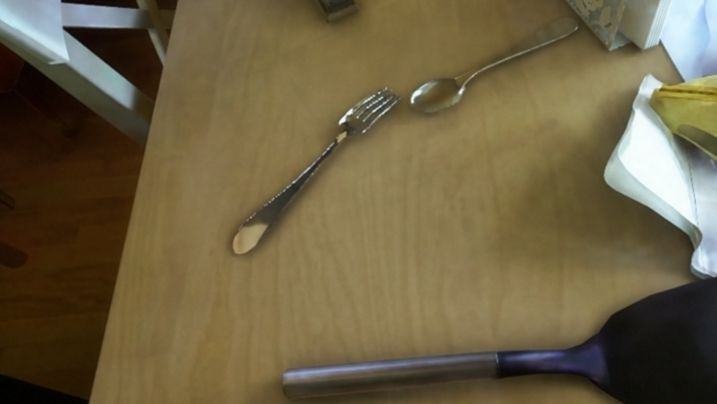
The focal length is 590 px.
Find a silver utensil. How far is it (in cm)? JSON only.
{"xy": [255, 229], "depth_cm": 51.1}
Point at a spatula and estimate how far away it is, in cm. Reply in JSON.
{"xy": [701, 349], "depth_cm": 41.3}
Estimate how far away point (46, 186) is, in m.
1.442
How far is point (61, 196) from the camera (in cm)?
142.5
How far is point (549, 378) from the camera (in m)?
0.439
